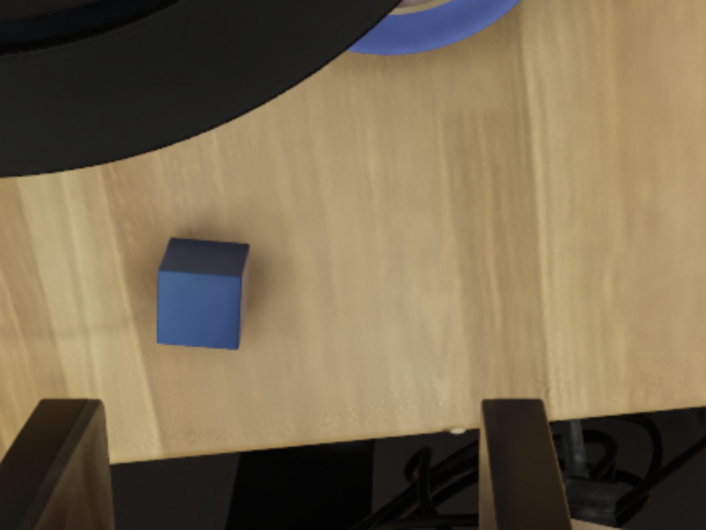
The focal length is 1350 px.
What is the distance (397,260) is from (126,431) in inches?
4.45

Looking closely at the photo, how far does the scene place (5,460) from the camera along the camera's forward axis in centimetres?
13.3

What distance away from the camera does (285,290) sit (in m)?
0.44

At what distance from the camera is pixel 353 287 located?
44.0 centimetres

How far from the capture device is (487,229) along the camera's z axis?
0.43 m

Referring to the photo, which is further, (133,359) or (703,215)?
(133,359)

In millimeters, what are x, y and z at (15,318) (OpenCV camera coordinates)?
(-111, 18, 448)

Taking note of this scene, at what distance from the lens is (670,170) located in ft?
1.38

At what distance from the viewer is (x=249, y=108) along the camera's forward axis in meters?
0.13

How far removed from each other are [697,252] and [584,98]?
6.5 cm

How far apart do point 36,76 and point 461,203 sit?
0.998 feet

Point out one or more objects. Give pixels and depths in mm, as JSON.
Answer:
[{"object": "blue cube", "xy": [188, 272], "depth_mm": 411}]

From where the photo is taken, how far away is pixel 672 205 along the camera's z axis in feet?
1.40

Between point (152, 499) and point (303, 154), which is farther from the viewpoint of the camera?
point (152, 499)

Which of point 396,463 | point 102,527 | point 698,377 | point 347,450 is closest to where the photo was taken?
point 102,527

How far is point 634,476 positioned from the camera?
0.64 metres

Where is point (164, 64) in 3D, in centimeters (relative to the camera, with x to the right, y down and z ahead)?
(-1.8, -1.9, 12.9)

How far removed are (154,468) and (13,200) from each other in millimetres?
948
